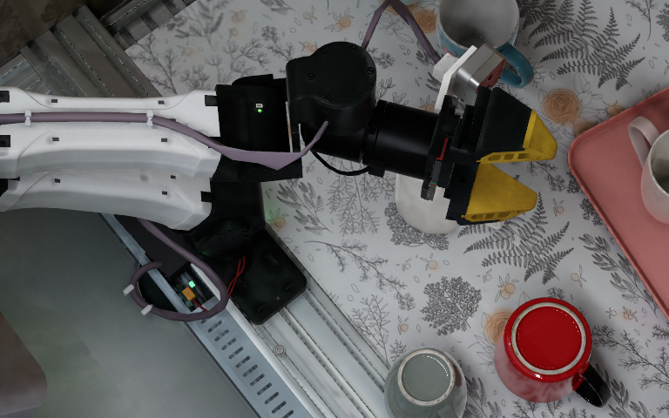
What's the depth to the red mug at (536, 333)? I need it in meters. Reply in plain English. Looks like 1.21m.
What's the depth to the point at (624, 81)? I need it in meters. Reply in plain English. Looks like 1.38m.
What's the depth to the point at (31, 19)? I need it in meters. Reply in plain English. Looks like 1.40m.
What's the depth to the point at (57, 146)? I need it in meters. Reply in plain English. Looks like 1.02m.
